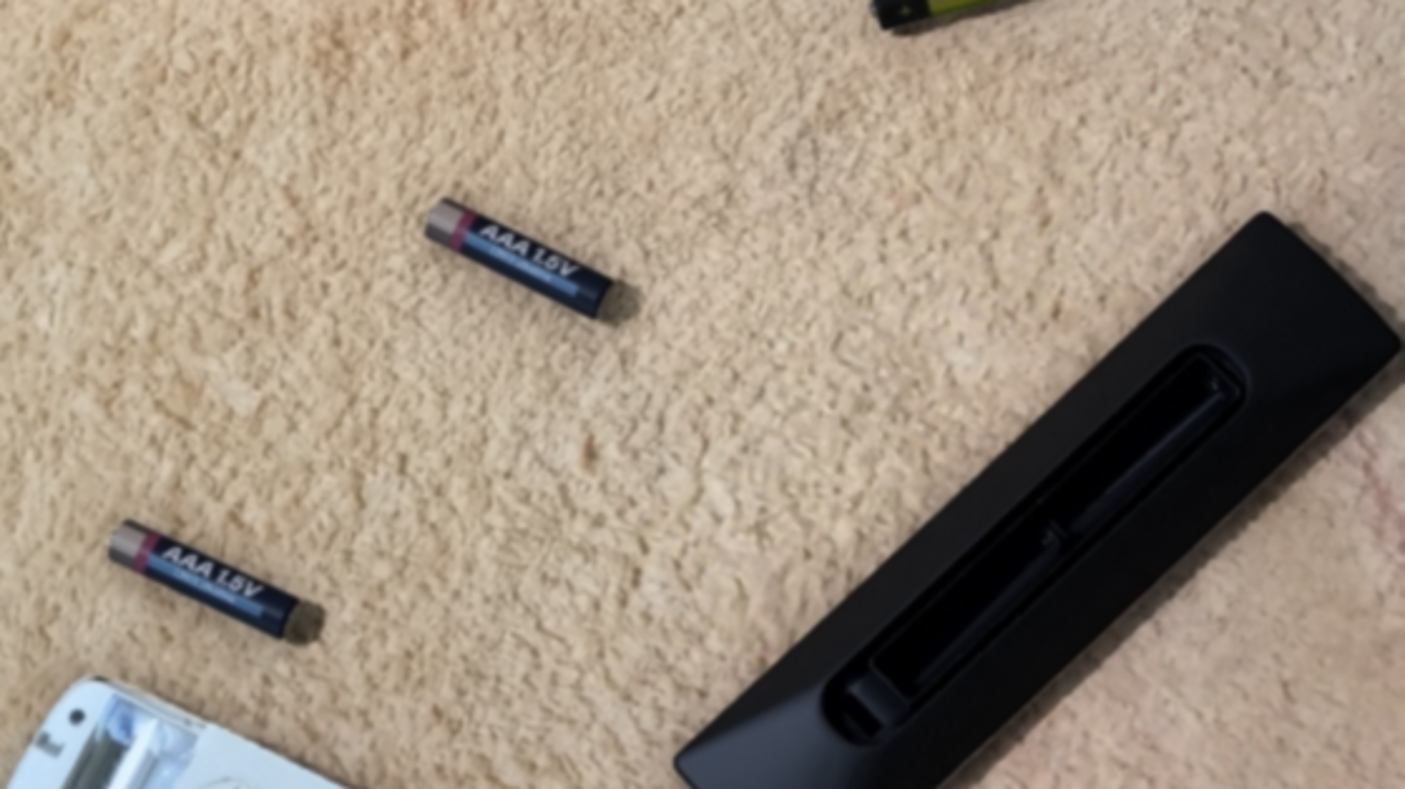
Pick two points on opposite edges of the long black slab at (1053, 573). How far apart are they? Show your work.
True size ≈ 4.4 cm
Opposite edges: (968, 482), (1107, 630)
Size in pixels = sqrt((1107 - 968)^2 + (630 - 482)^2) = 203 px
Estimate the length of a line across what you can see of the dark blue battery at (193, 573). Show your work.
True size ≈ 4.5 cm
Opposite edges: (111, 535), (296, 622)
Size in pixels = sqrt((296 - 111)^2 + (622 - 535)^2) = 204 px
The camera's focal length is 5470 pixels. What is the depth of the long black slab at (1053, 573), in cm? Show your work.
Distance from the camera = focal length * true size / size in pixels = 5470 * 4.4 / 203 = 118.6 cm
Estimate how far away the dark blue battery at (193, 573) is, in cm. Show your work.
Distance from the camera = focal length * true size / size in pixels = 5470 * 4.5 / 204 = 120.7 cm
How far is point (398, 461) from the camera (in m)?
1.205
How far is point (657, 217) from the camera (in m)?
1.214
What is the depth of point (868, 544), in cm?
119.0
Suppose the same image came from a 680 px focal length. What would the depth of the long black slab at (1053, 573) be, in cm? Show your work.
Distance from the camera = focal length * true size / size in pixels = 680 * 4.4 / 203 = 14.7 cm
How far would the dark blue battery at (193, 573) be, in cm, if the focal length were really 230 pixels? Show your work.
Distance from the camera = focal length * true size / size in pixels = 230 * 4.5 / 204 = 5.1 cm
